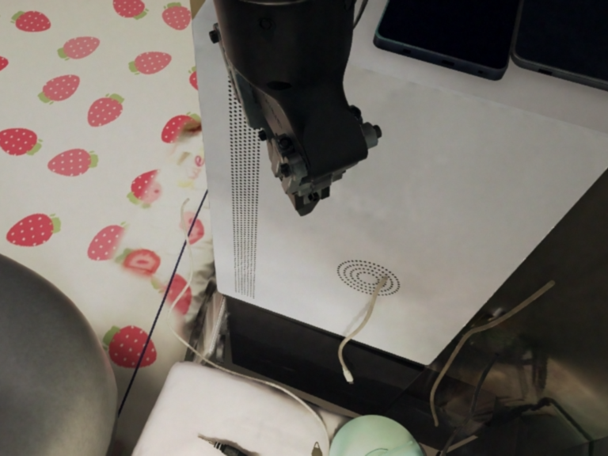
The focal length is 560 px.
Of the phone cable @ (350, 381) and the beige cable @ (494, 322), the one in front from the camera's view is the beige cable.
Looking through the camera, the surface at (237, 93) is about 26 cm away.
Seen from the camera, the surface at (545, 230) lies at a depth of 42 cm.
The surface at (257, 212) appears at a camera distance of 53 cm.
The distance from the camera to the surface at (294, 430) exceeds that to the surface at (424, 312) by 15 cm.
Ranking the surface at (365, 225) and the surface at (270, 42) by depth, the farther comes out as the surface at (365, 225).
